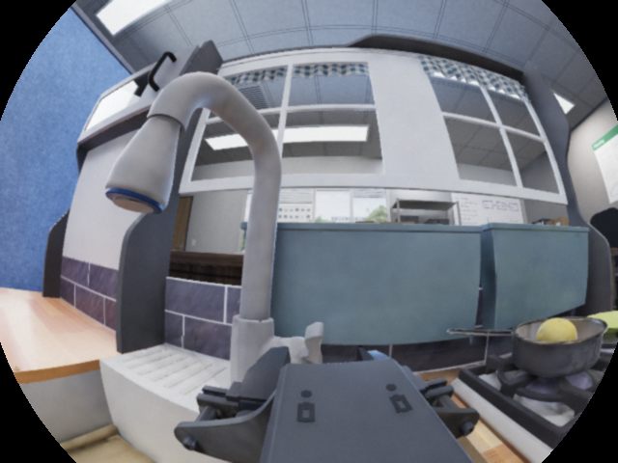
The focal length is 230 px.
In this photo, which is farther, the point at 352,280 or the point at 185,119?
the point at 352,280

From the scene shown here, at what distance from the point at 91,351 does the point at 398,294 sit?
33.4 centimetres

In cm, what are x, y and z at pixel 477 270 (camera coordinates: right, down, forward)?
(17.1, 4.0, 18.3)

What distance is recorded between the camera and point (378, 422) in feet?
0.08

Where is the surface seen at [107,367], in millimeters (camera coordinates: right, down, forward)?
(-198, 134, 130)

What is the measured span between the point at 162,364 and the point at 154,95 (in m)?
0.38

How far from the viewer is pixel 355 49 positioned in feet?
1.03

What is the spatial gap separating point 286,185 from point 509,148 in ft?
1.16

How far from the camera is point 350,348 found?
0.22 metres

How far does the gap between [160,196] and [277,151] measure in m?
0.13

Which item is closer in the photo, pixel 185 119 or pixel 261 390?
pixel 261 390

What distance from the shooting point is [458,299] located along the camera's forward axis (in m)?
0.18

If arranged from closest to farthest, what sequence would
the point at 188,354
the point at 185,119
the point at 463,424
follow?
the point at 463,424
the point at 185,119
the point at 188,354

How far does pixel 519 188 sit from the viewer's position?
0.23m

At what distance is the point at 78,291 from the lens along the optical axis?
0.811 feet

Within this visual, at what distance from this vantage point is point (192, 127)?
0.30m

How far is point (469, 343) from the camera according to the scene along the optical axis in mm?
197
